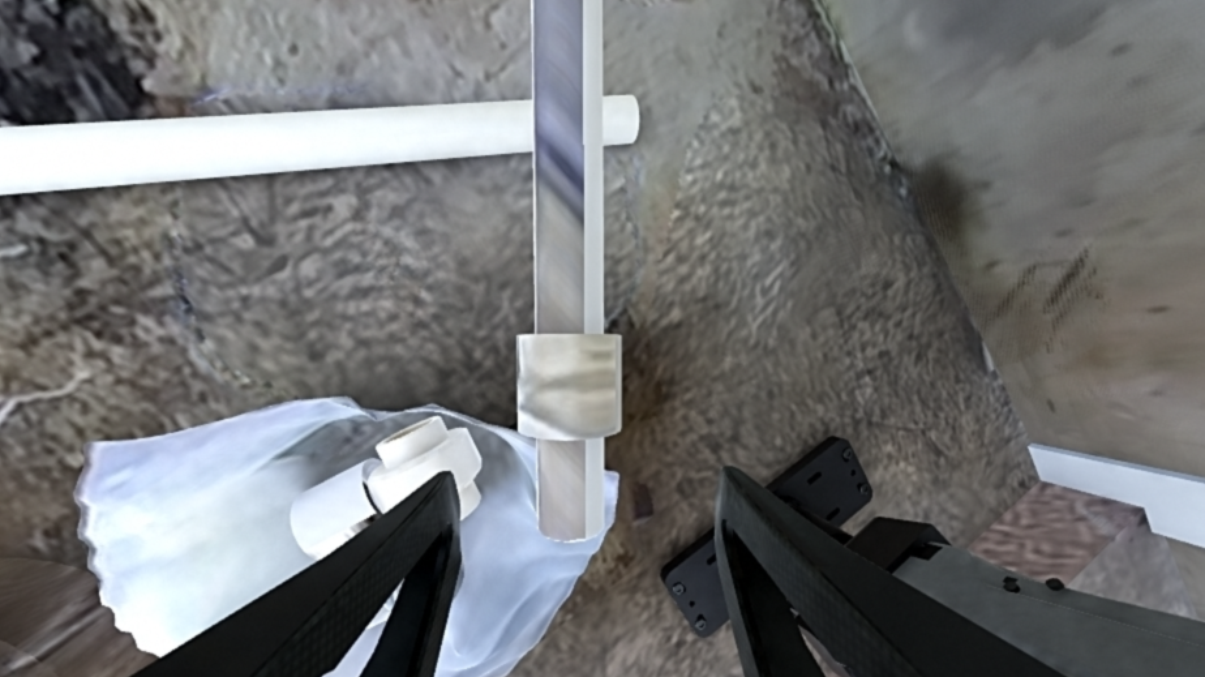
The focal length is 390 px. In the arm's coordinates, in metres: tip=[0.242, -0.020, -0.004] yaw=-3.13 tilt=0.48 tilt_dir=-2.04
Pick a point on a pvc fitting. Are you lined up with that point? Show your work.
Pvc fitting: at (556, 401)
Going straight down, the gripper lands at: (558, 446)
Error right in the image: about 0.000 m
Error up in the image: about 0.017 m
Image right, in the arm's axes = (cos(yaw), sin(yaw)) = (cos(-3.13), sin(-3.13)) = (-1.000, -0.012)
Image up, in the arm's axes = (-sin(yaw), cos(yaw)) = (0.012, -1.000)
Move = error right * image right + error up * image up = 0.000 * (-1.000, -0.012) + 0.017 * (0.012, -1.000) = (0.000, -0.017) m
New position = tip + move = (0.242, -0.020) + (0.000, -0.017) = (0.242, -0.037) m
Distance to move = sqrt(0.000^2 + (-0.017)^2) = 0.017 m
Lined up (within 0.02 m)? 0.017 < 0.02, so yes
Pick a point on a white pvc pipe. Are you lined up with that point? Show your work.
White pvc pipe: at (185, 158)
Going straight down, the gripper lands at: (558, 446)
Error right in the image: about -0.174 m
Error up in the image: about 0.137 m
Image right, in the arm's axes = (cos(yaw), sin(yaw)) = (cos(-3.13), sin(-3.13)) = (-1.000, -0.012)
Image up, in the arm's axes = (-sin(yaw), cos(yaw)) = (0.012, -1.000)
Move = error right * image right + error up * image up = -0.174 * (-1.000, -0.012) + 0.137 * (0.012, -1.000) = (0.176, -0.135) m
New position = tip + move = (0.242, -0.020) + (0.176, -0.135) = (0.418, -0.155) m
Distance to move = sqrt(0.176^2 + (-0.135)^2) = 0.222 m
Lined up (within 0.02 m)? 0.222 >= 0.02, so no
